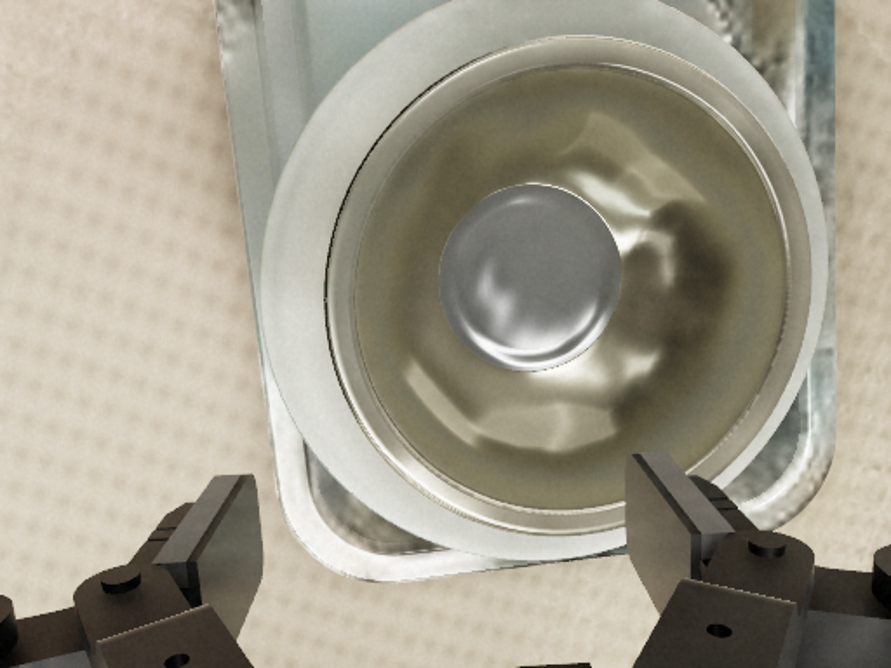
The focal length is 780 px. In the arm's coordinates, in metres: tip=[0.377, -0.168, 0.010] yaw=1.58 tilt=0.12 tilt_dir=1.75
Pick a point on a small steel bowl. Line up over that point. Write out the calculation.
Small steel bowl: pixel (602, 173)
Where the gripper would land: (401, 392)
Offset right in the picture ≈ 0.071 m
Offset up in the picture ≈ 0.063 m
Picture right, in the arm's axes = (cos(yaw), sin(yaw)) = (cos(1.58), sin(1.58)) = (-0.009, 1.000)
Picture up, in the arm's axes = (-sin(yaw), cos(yaw)) = (-1.000, -0.009)
Move = offset right × picture right + offset up × picture up = 0.071 × (-0.009, 1.000) + 0.063 × (-1.000, -0.009) = (-0.064, 0.070) m
Target = tip + move = (0.377, -0.168) + (-0.064, 0.070) = (0.313, -0.098) m
Distance to move = √((-0.064)² + 0.070²) = 0.095 m
Lined up already (within 0.02 m)? 0.095 ≥ 0.02, so no
